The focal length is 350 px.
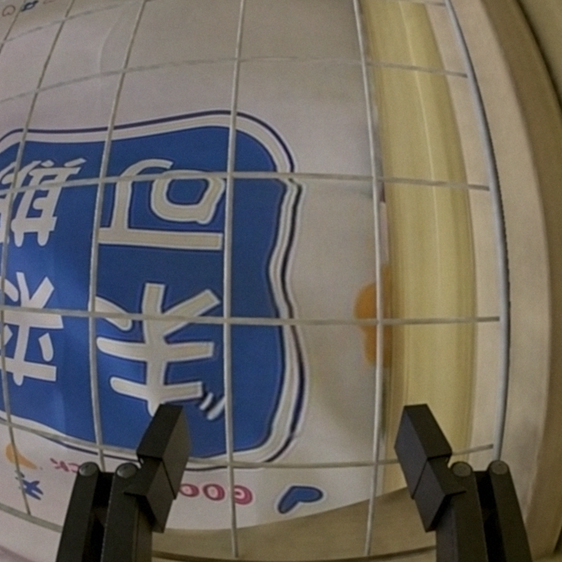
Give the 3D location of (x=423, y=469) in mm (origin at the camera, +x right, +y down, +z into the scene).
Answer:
(35, 47, 74)

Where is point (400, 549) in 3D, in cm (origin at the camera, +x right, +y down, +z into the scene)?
(4.6, 10.5, 10.6)

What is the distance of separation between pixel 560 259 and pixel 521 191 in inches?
1.04

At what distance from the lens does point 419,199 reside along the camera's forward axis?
0.25 m

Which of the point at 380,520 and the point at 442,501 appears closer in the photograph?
the point at 442,501

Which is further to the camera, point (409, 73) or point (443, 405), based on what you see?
point (409, 73)

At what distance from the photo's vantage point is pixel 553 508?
7.8cm

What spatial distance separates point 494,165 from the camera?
0.11 meters

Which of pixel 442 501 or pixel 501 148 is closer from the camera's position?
pixel 442 501

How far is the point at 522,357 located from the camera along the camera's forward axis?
0.315ft

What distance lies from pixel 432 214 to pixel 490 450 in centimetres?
16.8

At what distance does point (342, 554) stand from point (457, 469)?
74 mm

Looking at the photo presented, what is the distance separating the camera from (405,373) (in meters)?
0.29

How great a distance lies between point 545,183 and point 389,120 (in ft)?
0.87

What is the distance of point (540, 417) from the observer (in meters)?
0.08

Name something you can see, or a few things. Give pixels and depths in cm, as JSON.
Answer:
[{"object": "white wire grid panel", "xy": [505, 314], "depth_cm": 10.7}]

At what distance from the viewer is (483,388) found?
120mm

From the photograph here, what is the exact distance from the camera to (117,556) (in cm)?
4.8
